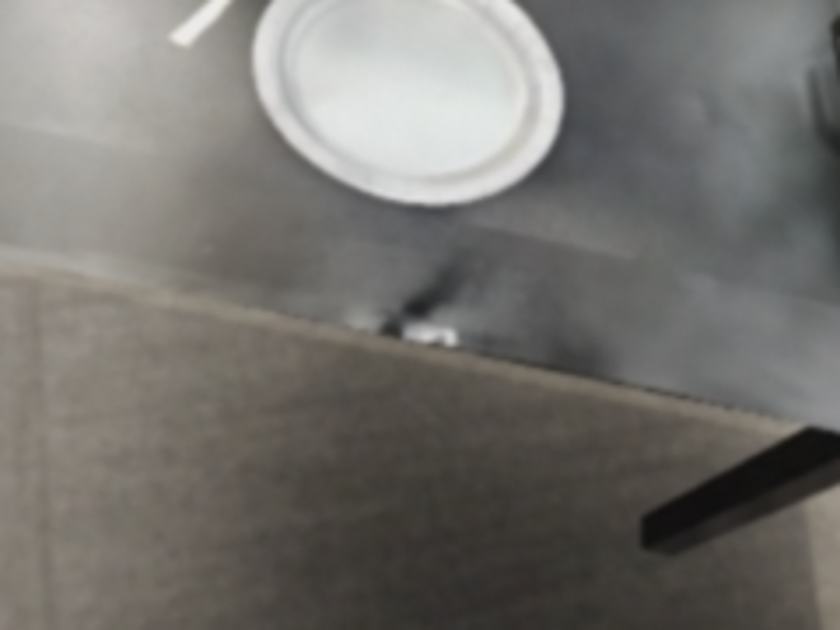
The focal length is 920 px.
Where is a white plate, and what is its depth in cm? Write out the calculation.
Position in the image: (376, 71)
Edges: (259, 29), (555, 128)
Span in pixels = sqrt((555 - 259)^2 + (128 - 29)^2) = 312 px
Real span ≈ 26.0 cm
Distance from the camera = focal length * real span / span in pixels = 920 * 26.0 / 312 = 76.7 cm
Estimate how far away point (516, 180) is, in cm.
72.9
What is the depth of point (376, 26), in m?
0.813
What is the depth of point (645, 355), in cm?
68.1
